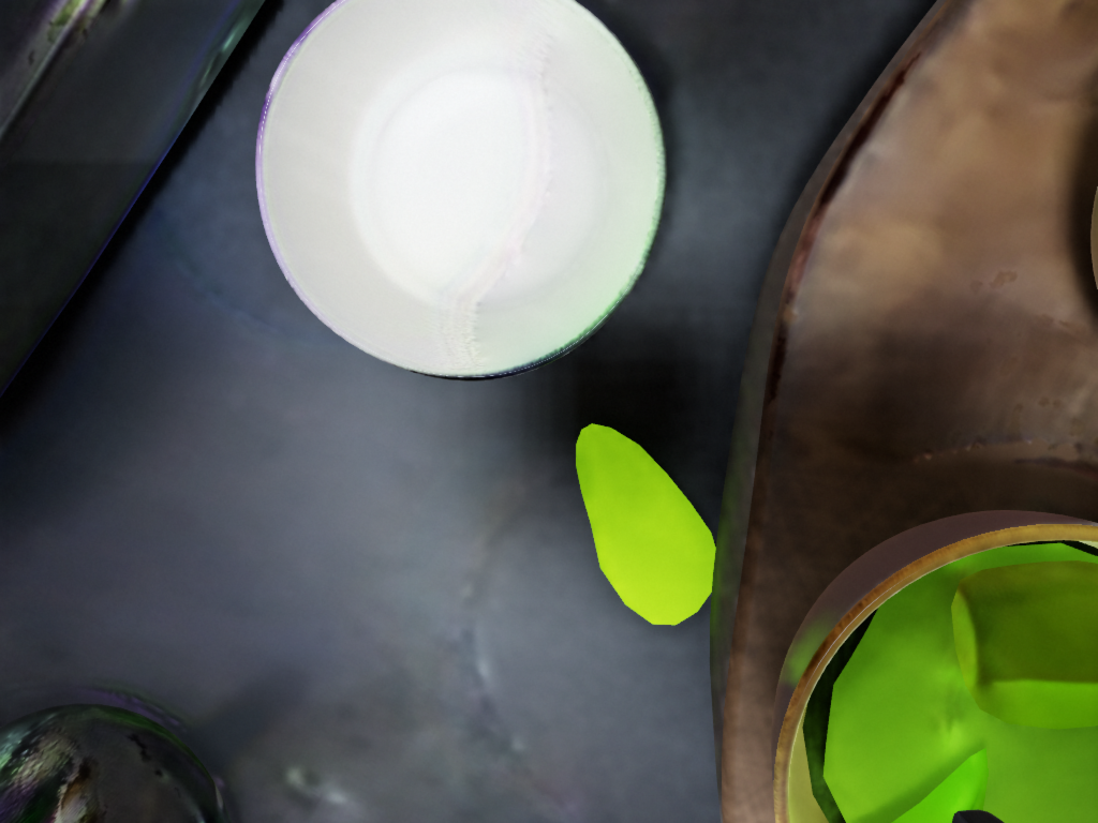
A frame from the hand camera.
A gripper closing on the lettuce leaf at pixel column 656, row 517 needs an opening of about 34 mm.
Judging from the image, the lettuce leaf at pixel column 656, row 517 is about 69 mm long.
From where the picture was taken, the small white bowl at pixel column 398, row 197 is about 361 mm away.
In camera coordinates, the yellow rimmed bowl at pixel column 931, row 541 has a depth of 244 mm.
